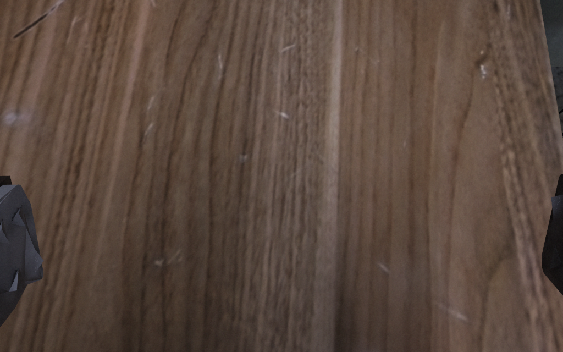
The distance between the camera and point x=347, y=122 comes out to 25 cm.
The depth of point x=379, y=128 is 25 cm.
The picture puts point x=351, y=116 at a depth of 26 cm.
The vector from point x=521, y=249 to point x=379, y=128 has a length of 8 cm.
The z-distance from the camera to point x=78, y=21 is 28 cm.
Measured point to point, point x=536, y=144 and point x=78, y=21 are 25 cm apart.
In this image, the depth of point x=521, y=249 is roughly 23 cm.
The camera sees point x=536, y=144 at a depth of 25 cm.
